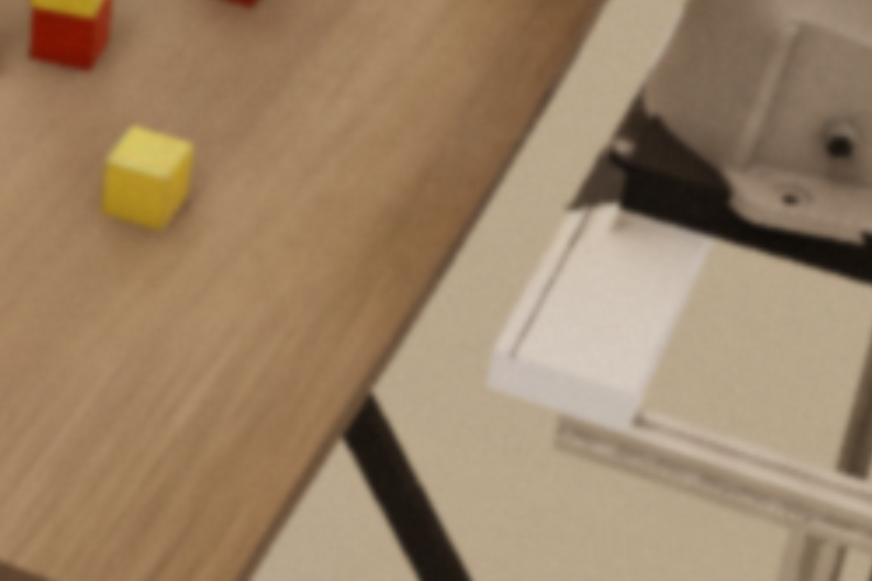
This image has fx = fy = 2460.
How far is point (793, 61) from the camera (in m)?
1.048
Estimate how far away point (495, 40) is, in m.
1.202
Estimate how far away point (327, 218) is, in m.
1.055
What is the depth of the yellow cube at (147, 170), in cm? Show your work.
Actual size ≈ 4.1 cm
Endpoints: (132, 223), (159, 133)
Size in the image = sqrt((159 - 132)^2 + (223 - 133)^2) = 94 px
Distance = focal length * actual size / size in the image = 2460 * 4.1 / 94 = 107.3 cm
